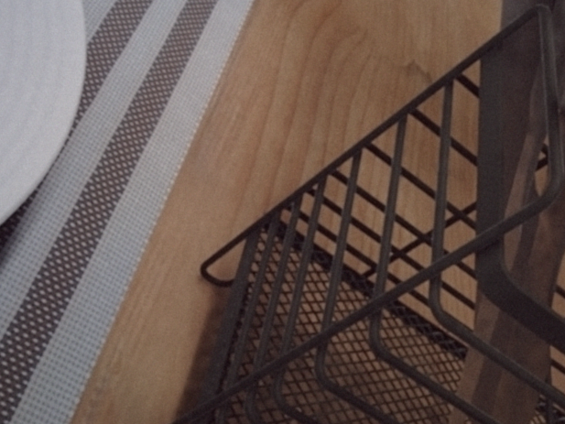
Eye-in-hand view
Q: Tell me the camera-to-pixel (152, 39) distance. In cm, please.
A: 31.7 cm.
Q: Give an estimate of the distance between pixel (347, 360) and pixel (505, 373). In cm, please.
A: 9.9 cm.
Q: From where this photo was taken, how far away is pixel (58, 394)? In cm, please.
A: 22.7 cm.
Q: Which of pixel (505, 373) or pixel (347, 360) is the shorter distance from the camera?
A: Pixel (505, 373).
